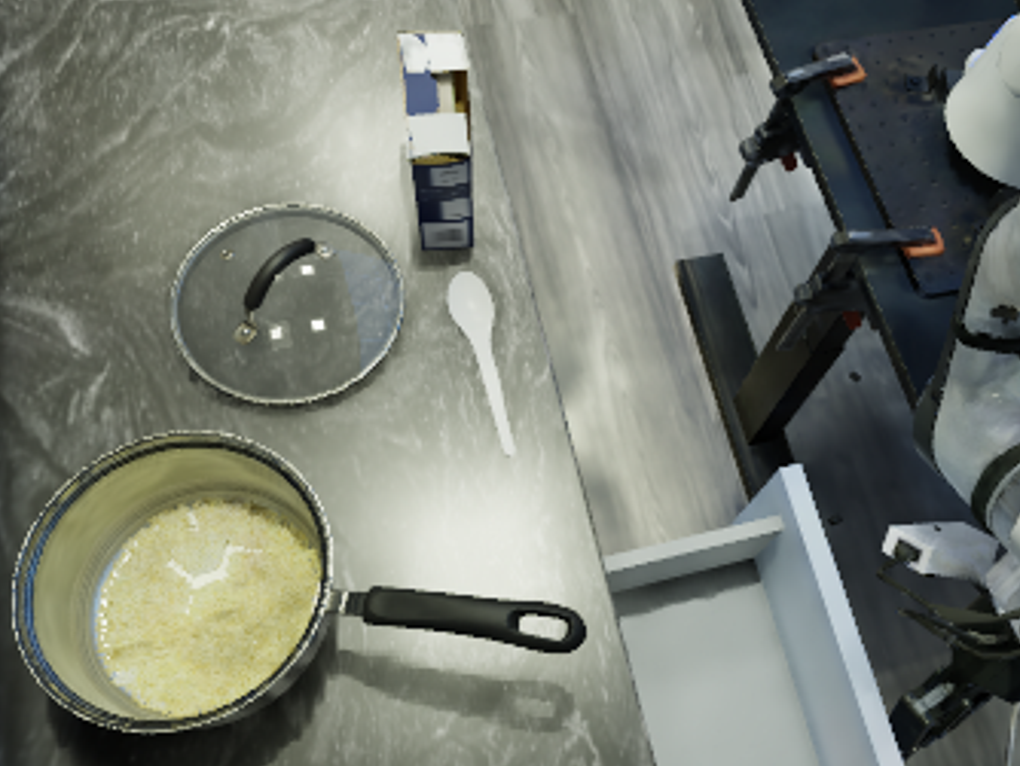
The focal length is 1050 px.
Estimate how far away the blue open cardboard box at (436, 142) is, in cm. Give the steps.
Actual size ~ 16.6 cm
Opposite edges: (432, 30), (441, 250)
Apparent size = sqrt((441 - 432)**2 + (250 - 30)**2) = 220 px
Depth = focal length * actual size / apparent size = 1050 * 16.6 / 220 = 79.2 cm
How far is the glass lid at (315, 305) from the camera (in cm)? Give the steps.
Actual size ~ 16.9 cm
Opposite edges: (167, 305), (403, 305)
Apparent size = 403 - 167 = 236 px
Depth = focal length * actual size / apparent size = 1050 * 16.9 / 236 = 75.2 cm
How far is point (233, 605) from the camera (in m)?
0.689
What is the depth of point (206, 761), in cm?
65.8
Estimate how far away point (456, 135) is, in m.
0.724
